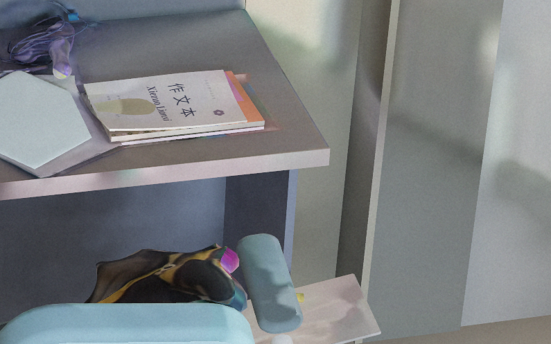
Between pixel (8, 128) and pixel (322, 277), which is at greater depth?
=> Pixel (322, 277) is deeper.
If you measured straight from pixel (8, 128) to the white paper near (2, 111) with a ruler, what would you get?
=> Best guess: 0.2 feet.
So how far away from us is the composition book near (207, 102) in this picture?
=> 12.3 feet.
Now determine: pixel (318, 230) or pixel (28, 113), which is farther from the camera?
=> It's pixel (318, 230).
How distant is the composition book near (207, 102) from pixel (318, 230)?
=> Around 2.6 feet.
